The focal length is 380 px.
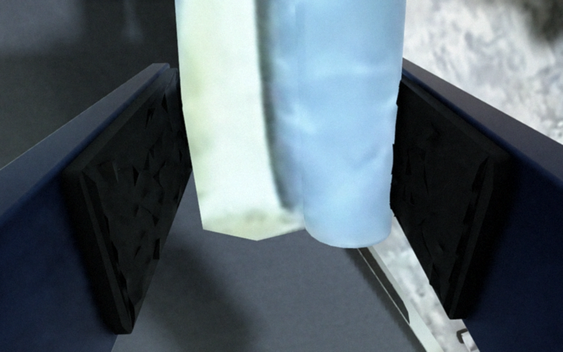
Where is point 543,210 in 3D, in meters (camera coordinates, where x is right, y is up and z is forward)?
(0.025, -0.003, 0.036)

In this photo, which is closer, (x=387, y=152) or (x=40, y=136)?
(x=387, y=152)

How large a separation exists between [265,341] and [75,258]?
331 mm

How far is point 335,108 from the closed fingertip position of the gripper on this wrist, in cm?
2.5

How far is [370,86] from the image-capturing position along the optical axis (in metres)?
0.065

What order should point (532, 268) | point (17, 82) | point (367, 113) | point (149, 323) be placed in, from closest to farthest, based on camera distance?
1. point (532, 268)
2. point (367, 113)
3. point (17, 82)
4. point (149, 323)

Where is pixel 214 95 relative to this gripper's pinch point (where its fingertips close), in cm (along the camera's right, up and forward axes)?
(-1.4, 0.4, -0.8)

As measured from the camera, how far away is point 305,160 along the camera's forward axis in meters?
0.078

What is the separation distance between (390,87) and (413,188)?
0.060ft

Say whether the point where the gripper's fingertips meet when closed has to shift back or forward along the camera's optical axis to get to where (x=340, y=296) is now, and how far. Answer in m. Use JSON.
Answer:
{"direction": "forward", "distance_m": 0.236}

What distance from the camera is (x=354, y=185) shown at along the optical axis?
72mm

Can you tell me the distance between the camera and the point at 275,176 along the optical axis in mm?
88

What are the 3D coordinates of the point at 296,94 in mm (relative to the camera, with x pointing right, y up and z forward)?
(3, 18, 83)

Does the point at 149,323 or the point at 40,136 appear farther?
the point at 149,323

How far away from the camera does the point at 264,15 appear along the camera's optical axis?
0.250 feet

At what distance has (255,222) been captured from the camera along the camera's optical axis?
0.092 metres

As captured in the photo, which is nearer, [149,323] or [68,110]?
[68,110]

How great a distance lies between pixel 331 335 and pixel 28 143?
28.9 centimetres

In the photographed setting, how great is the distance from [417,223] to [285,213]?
38mm

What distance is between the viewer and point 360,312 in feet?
1.096

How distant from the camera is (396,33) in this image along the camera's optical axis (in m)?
0.063

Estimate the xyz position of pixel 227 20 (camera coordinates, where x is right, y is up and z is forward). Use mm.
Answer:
(-11, 31, 76)

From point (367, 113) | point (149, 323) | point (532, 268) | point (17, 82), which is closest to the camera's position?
point (532, 268)

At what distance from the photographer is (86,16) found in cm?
23.7

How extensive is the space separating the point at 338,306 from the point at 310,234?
0.888ft

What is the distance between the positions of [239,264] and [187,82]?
24.7cm

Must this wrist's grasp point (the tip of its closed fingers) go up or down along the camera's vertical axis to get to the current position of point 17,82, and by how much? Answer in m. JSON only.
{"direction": "up", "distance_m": 0.048}
